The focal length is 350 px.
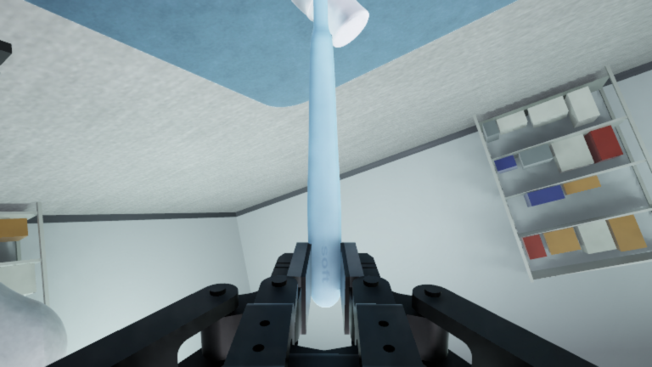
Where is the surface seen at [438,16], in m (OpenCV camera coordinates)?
(0.178, -0.265, 0.556)

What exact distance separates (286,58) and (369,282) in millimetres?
518

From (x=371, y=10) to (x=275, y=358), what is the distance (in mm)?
521

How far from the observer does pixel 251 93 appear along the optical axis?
2.126 ft

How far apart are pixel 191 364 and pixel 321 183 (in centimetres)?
7.7

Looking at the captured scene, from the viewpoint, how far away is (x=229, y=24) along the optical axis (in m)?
0.459

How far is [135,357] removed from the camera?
0.080 m

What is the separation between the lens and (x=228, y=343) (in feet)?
0.344

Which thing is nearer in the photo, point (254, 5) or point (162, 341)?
point (162, 341)

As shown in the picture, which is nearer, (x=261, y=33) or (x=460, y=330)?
(x=460, y=330)

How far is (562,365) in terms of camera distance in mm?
76

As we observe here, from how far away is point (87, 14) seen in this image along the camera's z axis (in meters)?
0.391

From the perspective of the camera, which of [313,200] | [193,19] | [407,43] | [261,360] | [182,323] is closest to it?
[261,360]

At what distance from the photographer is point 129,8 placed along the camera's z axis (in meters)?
0.397

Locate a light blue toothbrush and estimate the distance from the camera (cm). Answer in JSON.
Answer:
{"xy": [324, 265], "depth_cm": 15.2}

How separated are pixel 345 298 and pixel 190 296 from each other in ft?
0.167

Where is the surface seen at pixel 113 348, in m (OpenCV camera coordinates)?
(-0.049, 0.038, 0.081)

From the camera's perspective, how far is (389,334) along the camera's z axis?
0.258ft
